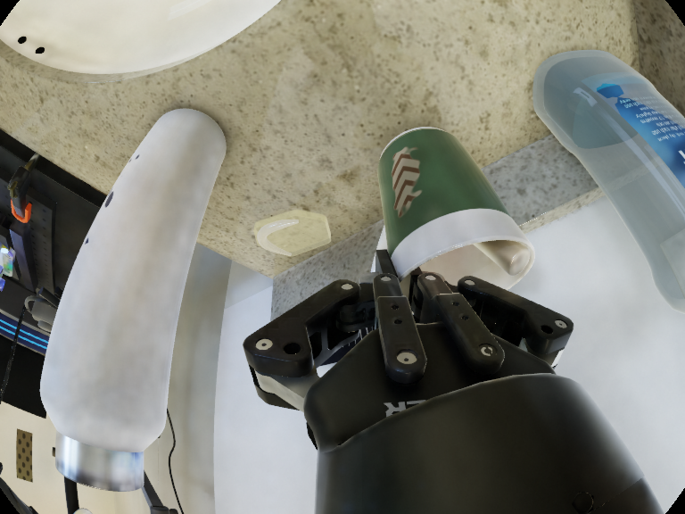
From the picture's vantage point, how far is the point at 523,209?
0.692 ft

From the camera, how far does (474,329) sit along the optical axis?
85 mm

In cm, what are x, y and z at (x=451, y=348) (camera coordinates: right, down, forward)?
(3.6, 3.0, 8.7)

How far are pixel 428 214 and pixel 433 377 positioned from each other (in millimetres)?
88

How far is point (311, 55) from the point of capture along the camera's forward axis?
6.40 inches

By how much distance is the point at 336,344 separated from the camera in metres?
0.121

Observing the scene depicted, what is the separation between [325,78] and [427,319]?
17.6 centimetres

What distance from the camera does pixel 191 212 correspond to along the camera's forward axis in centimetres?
15.8

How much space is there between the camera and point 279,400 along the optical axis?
91mm

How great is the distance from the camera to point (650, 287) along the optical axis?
0.127 metres

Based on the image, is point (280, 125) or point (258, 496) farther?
point (258, 496)

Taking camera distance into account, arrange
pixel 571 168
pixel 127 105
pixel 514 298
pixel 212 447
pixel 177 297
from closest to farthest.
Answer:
pixel 514 298, pixel 177 297, pixel 127 105, pixel 571 168, pixel 212 447

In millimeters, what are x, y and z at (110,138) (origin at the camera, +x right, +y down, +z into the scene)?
(-218, -111, 188)

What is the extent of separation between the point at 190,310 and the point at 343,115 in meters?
0.806

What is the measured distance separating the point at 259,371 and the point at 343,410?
35mm

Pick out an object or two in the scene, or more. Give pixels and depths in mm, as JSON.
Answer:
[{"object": "tall white bottle", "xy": [88, 368], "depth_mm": 78}]

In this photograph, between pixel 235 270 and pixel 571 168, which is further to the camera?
pixel 235 270

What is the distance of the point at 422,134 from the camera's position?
0.582 ft
